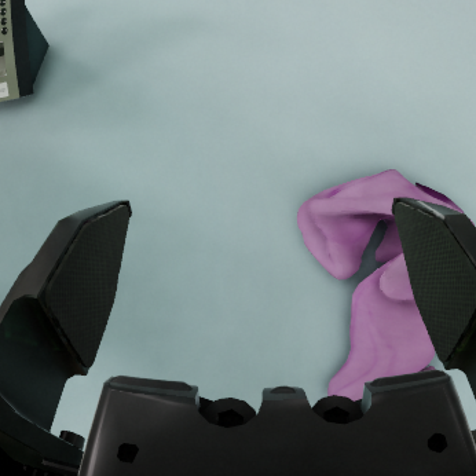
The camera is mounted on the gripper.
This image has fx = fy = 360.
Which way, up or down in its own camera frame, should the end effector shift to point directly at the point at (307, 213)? Down
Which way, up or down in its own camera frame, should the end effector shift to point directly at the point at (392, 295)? Down
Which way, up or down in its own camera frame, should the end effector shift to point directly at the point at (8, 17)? Up
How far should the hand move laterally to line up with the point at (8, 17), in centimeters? 27.4 centimeters left
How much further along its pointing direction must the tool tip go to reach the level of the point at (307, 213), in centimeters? About 14.1 centimeters
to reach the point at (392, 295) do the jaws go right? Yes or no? Yes
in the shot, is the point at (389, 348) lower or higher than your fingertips Lower
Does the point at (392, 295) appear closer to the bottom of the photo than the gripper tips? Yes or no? Yes
